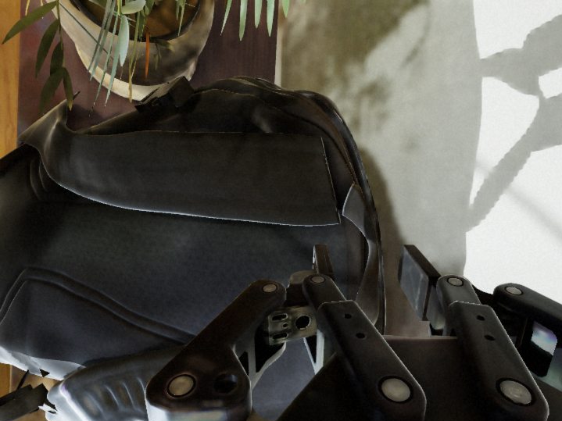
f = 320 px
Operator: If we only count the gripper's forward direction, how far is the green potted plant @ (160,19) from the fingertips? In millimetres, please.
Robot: About 246 millimetres.
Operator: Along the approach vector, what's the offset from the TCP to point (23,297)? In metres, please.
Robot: 0.105 metres more.
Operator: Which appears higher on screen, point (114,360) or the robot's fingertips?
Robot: In the picture, the robot's fingertips appear higher than point (114,360).
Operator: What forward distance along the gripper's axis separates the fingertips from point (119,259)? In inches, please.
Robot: 3.8 inches forward.
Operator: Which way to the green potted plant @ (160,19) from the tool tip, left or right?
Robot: Confirmed: left.
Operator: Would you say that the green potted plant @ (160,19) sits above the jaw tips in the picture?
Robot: Yes.
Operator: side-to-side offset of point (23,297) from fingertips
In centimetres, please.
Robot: Just about 29.6 centimetres left.
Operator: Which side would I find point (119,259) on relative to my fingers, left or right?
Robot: left
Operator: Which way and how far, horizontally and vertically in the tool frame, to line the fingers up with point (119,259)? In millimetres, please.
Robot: The gripper should go 192 millimetres left and 46 millimetres down.
